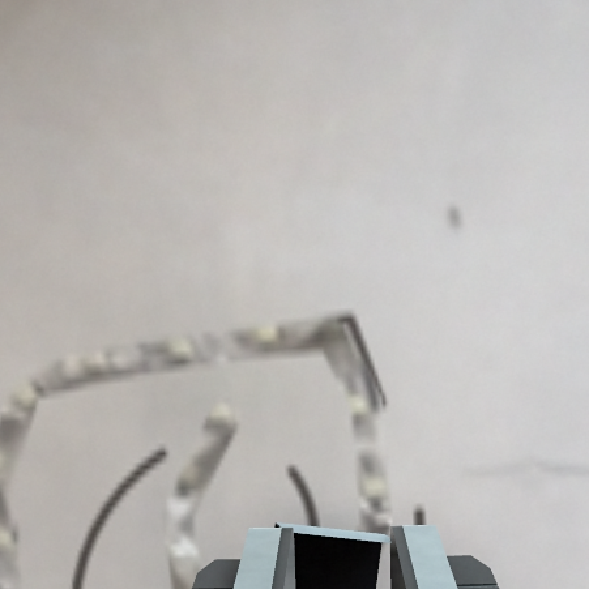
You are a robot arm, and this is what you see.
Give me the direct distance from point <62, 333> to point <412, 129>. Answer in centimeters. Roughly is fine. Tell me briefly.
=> Straight-line distance, point <62, 333> to point <412, 129>: 8 cm.
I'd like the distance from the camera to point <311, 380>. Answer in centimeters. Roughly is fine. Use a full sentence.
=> The range from the camera to point <311, 380> is 20 cm.
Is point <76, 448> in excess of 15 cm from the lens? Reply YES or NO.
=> YES
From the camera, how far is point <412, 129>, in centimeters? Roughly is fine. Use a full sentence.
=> The camera is separated from point <412, 129> by 20 cm.
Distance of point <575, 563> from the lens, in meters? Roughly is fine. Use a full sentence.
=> In this image, the depth of point <575, 563> is roughly 0.21 m.
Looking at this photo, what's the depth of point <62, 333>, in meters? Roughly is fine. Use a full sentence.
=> In this image, the depth of point <62, 333> is roughly 0.20 m.
